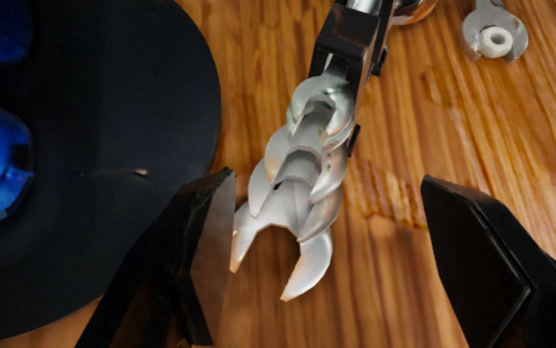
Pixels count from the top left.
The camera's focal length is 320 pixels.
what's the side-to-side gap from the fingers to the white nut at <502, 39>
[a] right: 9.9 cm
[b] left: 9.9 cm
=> [a]
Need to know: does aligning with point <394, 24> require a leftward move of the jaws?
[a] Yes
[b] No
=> [b]
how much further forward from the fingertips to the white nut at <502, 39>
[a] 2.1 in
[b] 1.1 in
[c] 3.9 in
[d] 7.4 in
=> [c]
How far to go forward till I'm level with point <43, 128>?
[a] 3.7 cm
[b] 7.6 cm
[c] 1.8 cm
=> [a]
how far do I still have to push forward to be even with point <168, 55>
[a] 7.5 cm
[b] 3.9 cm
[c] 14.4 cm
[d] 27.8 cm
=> [a]
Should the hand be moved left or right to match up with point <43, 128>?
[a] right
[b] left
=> [b]
